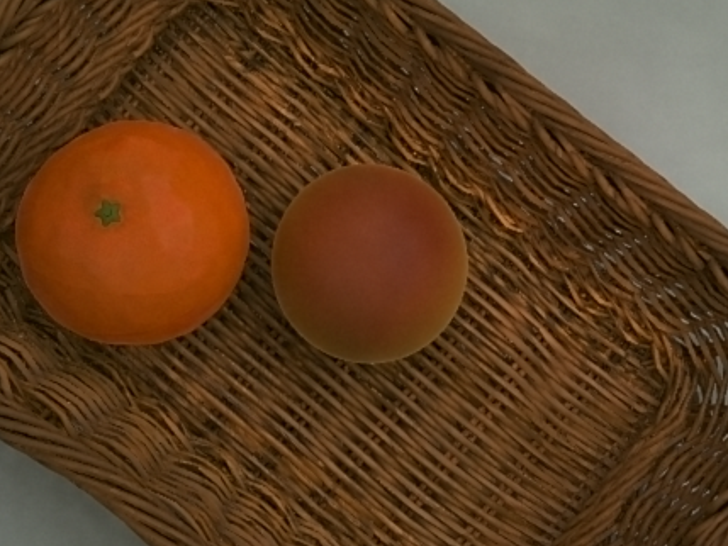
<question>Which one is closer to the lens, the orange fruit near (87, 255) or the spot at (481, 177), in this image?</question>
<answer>The orange fruit near (87, 255).</answer>
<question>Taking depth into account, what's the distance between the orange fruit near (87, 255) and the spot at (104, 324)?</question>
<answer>2.4 centimetres.</answer>
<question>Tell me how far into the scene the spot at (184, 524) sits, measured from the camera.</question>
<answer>36.1 centimetres.</answer>
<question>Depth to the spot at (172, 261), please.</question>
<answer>35.4 centimetres.</answer>
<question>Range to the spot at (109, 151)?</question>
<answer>36.0 centimetres.</answer>
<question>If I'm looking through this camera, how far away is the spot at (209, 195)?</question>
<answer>36.3 centimetres.</answer>
